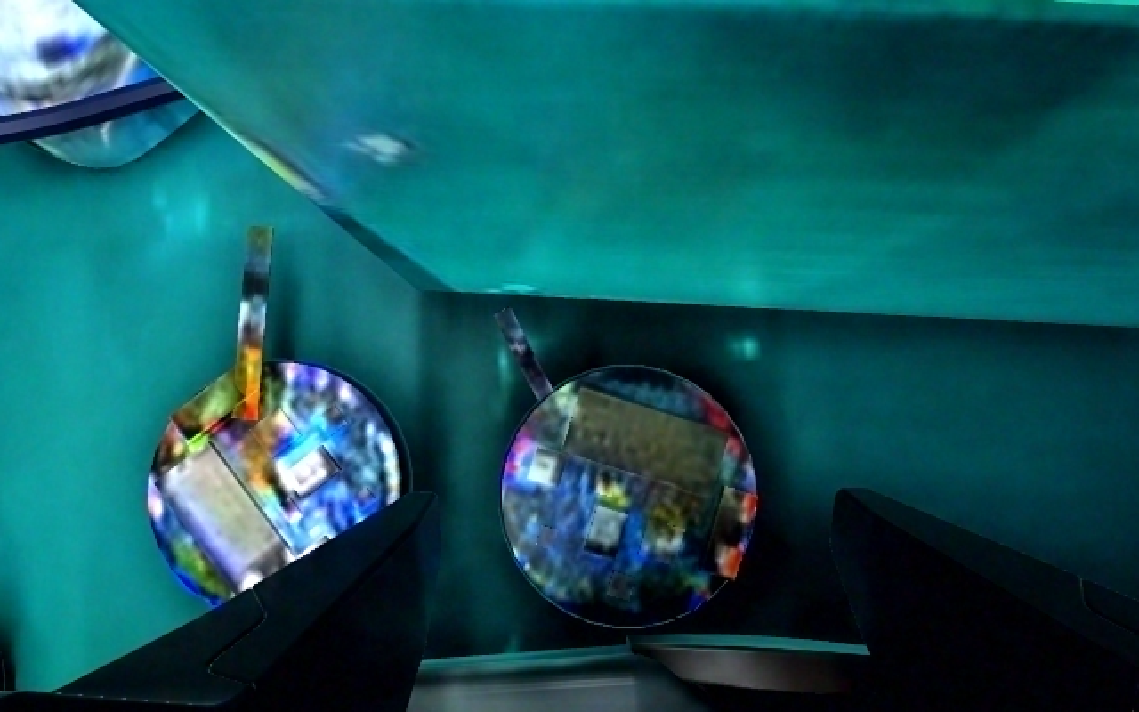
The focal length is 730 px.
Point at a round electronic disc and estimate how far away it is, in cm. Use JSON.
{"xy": [652, 465], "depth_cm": 12.6}
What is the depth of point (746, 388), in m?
0.139
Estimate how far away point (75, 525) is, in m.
0.137
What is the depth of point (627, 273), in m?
0.113
